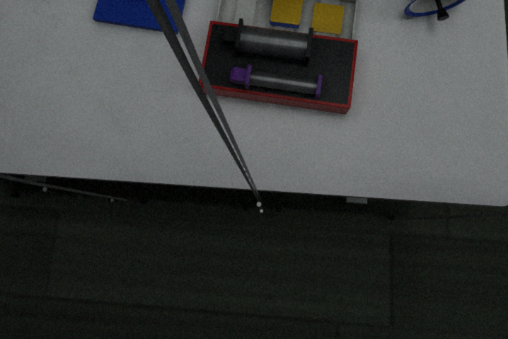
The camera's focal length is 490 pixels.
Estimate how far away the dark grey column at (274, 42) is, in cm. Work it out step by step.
True span ≈ 13.5 cm
Opposite edges: (221, 35), (311, 47)
Apparent span = √((311 - 221)² + (47 - 35)²) = 91 px
Distance from the camera = focal length × true span / apparent span = 490 × 13.5 / 91 = 72.7 cm
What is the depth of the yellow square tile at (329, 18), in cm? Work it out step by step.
True span ≈ 4.8 cm
Opposite edges: (312, 16), (342, 20)
Apparent span = √((342 - 312)² + (20 - 16)²) = 30 px
Distance from the camera = focal length × true span / apparent span = 490 × 4.8 / 30 = 78.4 cm
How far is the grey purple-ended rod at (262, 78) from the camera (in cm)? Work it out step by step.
True span ≈ 13.6 cm
Opposite edges: (229, 74), (321, 87)
Apparent span = √((321 - 229)² + (87 - 74)²) = 93 px
Distance from the camera = focal length × true span / apparent span = 490 × 13.6 / 93 = 71.7 cm
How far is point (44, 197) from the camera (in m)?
1.522
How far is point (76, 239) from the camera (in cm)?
148.5
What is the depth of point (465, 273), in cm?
140.8
